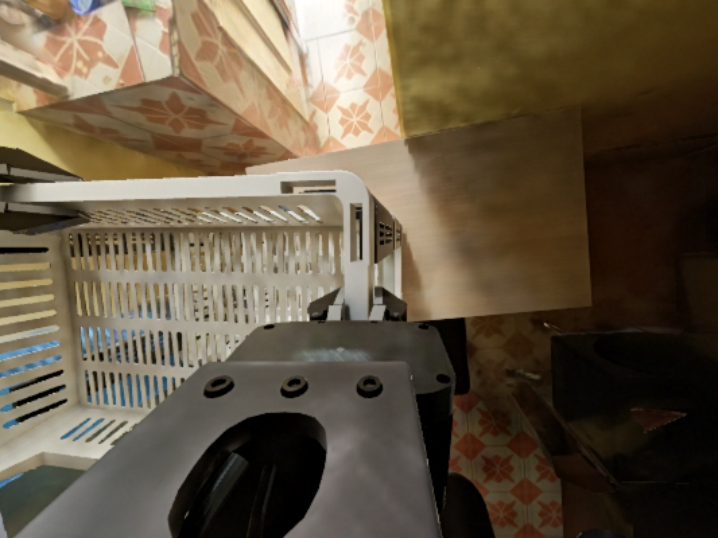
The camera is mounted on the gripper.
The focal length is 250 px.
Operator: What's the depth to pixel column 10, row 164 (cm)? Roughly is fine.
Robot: 23 centimeters.
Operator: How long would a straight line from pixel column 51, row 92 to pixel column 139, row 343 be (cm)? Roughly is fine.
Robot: That's roughly 76 centimeters.
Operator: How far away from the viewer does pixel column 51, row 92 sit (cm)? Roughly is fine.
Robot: It's about 66 centimeters away.
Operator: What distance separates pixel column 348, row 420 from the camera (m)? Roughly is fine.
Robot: Around 0.04 meters.
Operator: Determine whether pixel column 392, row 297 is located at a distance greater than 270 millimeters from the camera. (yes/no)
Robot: No
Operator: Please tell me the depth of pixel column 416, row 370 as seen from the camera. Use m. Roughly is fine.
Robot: Around 0.08 meters.
